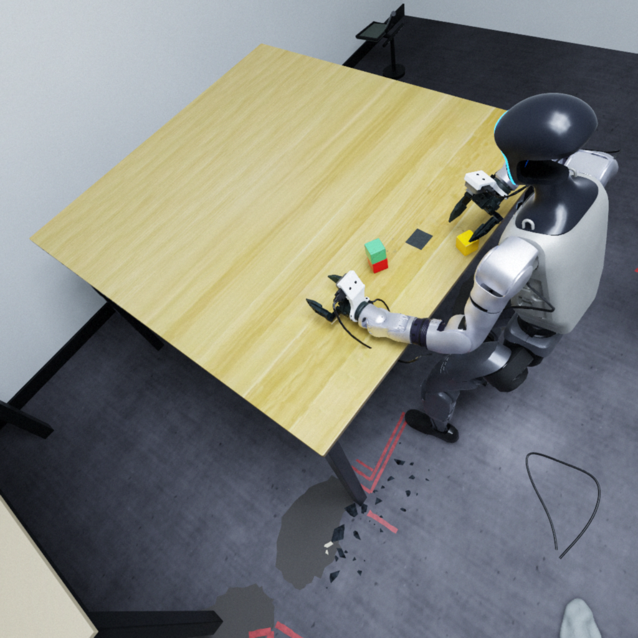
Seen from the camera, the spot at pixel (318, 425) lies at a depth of 1.03 metres.
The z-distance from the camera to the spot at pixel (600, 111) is 2.45 metres.
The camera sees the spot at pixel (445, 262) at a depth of 1.19 metres.
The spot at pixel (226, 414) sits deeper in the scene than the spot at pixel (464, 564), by 0.43 metres.
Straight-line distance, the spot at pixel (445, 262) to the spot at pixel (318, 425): 0.52 metres.
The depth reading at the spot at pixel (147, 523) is 1.78 metres.
